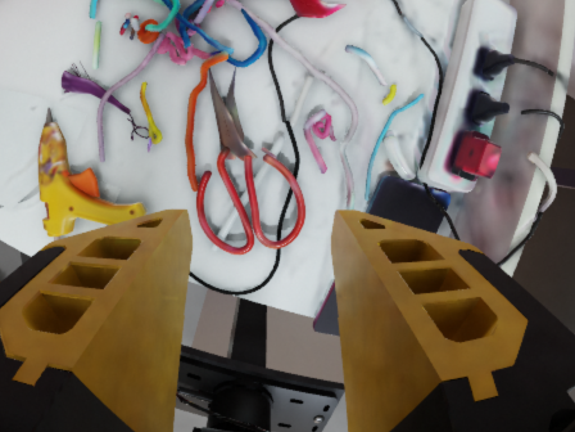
Question: What distance separates the yellow hot glue gun near (76, 192) from the camera? Measure in cm. A rough figure will do. Don't use digits.
Answer: Thirty centimetres

Question: With pixel (395, 392) as zero, what's the depth of the white power strip near (497, 22)? Measure in cm. A rough figure will do. Don't use digits.
Answer: Twenty-one centimetres

Question: What is the distance between the camera and pixel (397, 152)? Measure in cm. A rough figure will do. Don't use digits.
Answer: Thirty-one centimetres

Question: which of pixel (195, 311) and pixel (551, 176) does the camera see from farther away
Answer: Pixel (195, 311)

Question: Compute the depth of pixel (139, 25) in camera coordinates. Measure in cm. A rough figure will do. Don't use digits.
Answer: Twenty-seven centimetres

Question: Pixel (230, 50) — depth? Measure in cm. A rough figure will do. Don't use digits.
Answer: Twenty-eight centimetres

